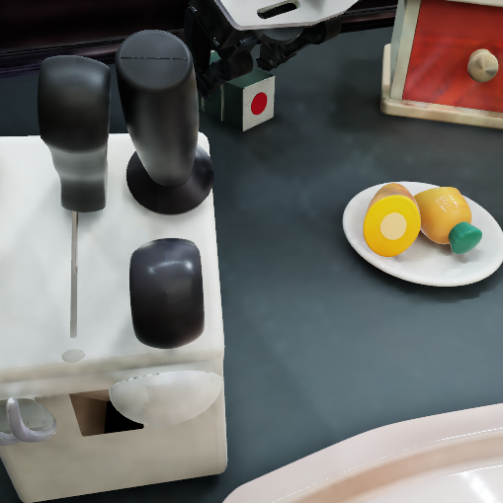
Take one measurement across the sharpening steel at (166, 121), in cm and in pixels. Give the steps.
Actual size: about 1.5 cm
Endpoints: (126, 126), (198, 118)
Size in the image = sqrt((198 - 126)^2 + (126 - 118)^2) = 72 px
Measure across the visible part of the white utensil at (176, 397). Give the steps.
Actual size: about 2.7 cm
Endpoints: (112, 404), (219, 393)
Size in the image = sqrt((219 - 112)^2 + (404 - 393)^2) = 108 px
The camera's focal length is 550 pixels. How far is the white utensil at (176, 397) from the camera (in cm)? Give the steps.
Distance = focal length * actual size / size in the image = 550 * 2.7 / 108 = 13.8 cm
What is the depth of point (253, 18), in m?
0.32
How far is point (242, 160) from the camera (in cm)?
40.5
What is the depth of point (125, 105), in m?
0.11
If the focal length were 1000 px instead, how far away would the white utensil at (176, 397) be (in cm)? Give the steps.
Distance = focal length * actual size / size in the image = 1000 * 2.7 / 108 = 25.0 cm
